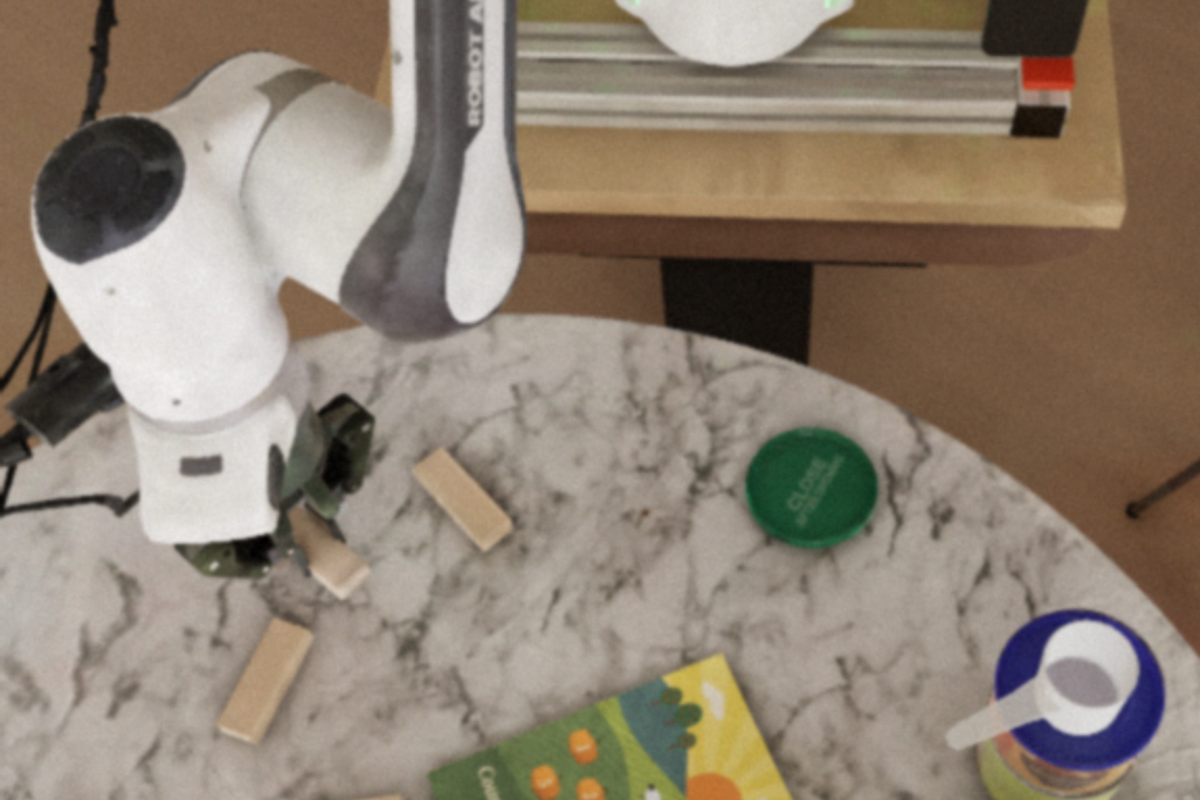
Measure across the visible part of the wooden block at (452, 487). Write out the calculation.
Real size ≈ 7.7 cm
Endpoints: (425, 459), (501, 539)
Size in the image = √((501 − 425)² + (539 − 459)²) = 110 px
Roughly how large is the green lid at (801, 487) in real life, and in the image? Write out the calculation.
Real size ≈ 8.6 cm
Endpoints: (745, 487), (877, 487)
Size in the image = 877 − 745 = 132 px
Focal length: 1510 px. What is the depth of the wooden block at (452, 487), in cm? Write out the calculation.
Depth = focal length × real size ÷ size in the image = 1510 × 7.7 ÷ 110 = 105.7 cm
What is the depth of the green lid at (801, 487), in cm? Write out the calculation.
Depth = focal length × real size ÷ size in the image = 1510 × 8.6 ÷ 132 = 98.4 cm
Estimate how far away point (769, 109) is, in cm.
117.0
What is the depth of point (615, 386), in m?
1.046
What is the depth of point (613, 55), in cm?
119.0
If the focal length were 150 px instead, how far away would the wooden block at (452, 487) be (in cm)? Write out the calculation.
Depth = focal length × real size ÷ size in the image = 150 × 7.7 ÷ 110 = 10.5 cm
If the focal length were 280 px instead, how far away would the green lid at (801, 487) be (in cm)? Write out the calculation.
Depth = focal length × real size ÷ size in the image = 280 × 8.6 ÷ 132 = 18.2 cm
